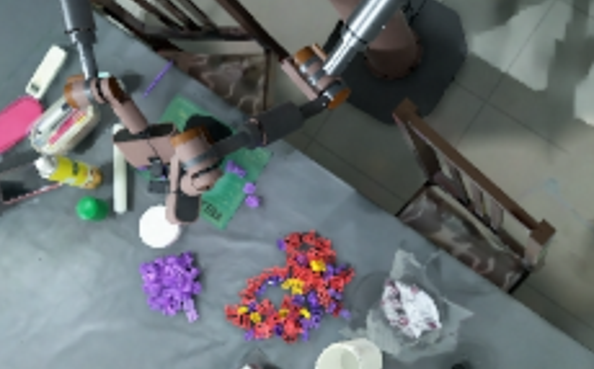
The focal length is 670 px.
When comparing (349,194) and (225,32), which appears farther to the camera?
(225,32)

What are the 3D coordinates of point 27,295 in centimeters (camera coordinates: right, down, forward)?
(-64.6, 27.7, 183.3)

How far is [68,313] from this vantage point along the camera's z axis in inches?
70.38

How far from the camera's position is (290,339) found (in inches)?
62.54

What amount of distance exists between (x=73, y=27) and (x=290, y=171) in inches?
21.11

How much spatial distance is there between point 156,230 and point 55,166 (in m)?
0.258

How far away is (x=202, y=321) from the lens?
1.668 metres

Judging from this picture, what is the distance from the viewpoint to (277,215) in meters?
1.650

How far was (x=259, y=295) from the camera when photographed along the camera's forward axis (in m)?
1.629

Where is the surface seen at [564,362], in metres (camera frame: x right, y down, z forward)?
(0.576, 0.389, 1.371)

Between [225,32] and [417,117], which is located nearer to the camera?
[417,117]

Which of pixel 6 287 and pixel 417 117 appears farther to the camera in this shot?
pixel 6 287

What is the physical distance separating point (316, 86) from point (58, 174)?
2.169ft

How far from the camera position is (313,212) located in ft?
5.319

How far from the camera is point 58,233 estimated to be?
183.5 centimetres

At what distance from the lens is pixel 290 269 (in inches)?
63.66

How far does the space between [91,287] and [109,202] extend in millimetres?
212
